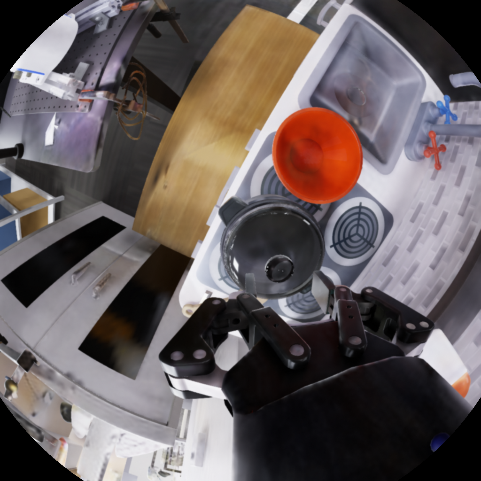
From the lens, the red cross-shaped tap handle at (433,149) is about 164 mm away.
In the wrist camera view, aligning the jaws with the black pot lid at (270,246) takes a move of 7 mm to the left and 21 mm up.
The hand-frame displacement from the fingertips to the faucet at (432,127) is 260 mm to the right, 207 mm up and 47 mm forward.
The TCP must translate sideways to align with the red cross-shaped tap handle at (433,149), by 239 mm to the right.
The black pot lid at (270,246) lies at roughly 201 mm from the camera.
The gap between the jaw tips and the spot at pixel (289,181) is about 120 mm.
Relative to the gripper's fingertips, the orange bowl at (314,141) is positioned 59 mm to the right, 149 mm up and 94 mm forward.
The TCP must translate sideways to align with the spot at pixel (320,181), by 65 mm to the right.
